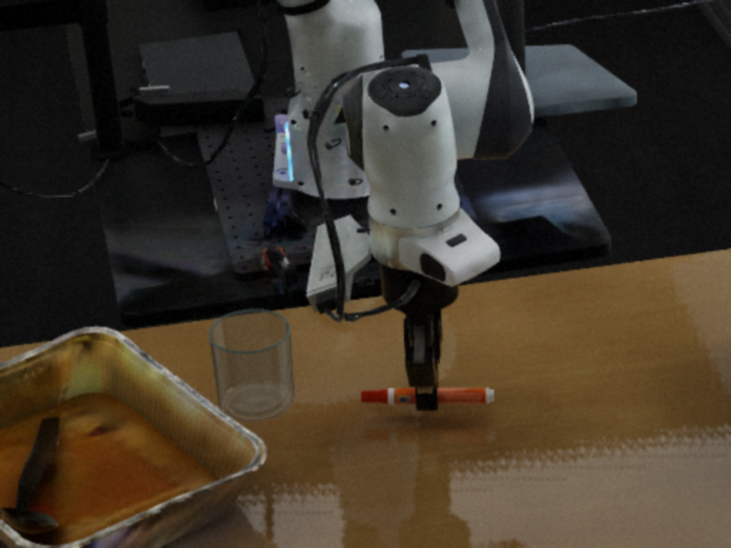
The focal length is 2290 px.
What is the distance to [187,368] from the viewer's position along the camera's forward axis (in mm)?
2408

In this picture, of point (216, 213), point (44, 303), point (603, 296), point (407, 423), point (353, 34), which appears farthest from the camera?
point (44, 303)

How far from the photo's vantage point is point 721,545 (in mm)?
2094

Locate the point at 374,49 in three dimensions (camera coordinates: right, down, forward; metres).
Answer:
(0.011, -0.267, 2.716)

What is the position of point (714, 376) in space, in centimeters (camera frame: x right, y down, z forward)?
(35.7, 10.4, 233.6)

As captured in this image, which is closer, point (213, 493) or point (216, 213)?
point (213, 493)

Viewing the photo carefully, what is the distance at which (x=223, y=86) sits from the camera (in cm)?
315.5

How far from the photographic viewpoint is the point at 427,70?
2.133 m

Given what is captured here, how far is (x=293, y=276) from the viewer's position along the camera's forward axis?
8.653 ft

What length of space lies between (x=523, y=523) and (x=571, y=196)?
769 mm

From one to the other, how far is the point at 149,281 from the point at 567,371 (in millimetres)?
596

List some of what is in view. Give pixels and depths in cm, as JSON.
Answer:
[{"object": "black utensil", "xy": [17, 520], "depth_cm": 212.1}, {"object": "orange marker", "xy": [481, 398], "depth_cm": 228.1}, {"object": "grey rectangular slab", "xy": [571, 87], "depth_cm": 303.3}, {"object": "clear glass", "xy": [250, 378], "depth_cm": 228.0}, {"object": "dark rectangular box", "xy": [177, 107], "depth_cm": 303.8}]

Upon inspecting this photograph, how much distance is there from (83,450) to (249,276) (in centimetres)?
48.0

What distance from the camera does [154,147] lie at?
9.899ft

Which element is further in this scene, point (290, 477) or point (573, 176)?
point (573, 176)

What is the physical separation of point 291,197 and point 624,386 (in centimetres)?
65.0

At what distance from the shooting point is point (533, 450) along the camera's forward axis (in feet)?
7.358

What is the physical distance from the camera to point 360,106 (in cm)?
217.6
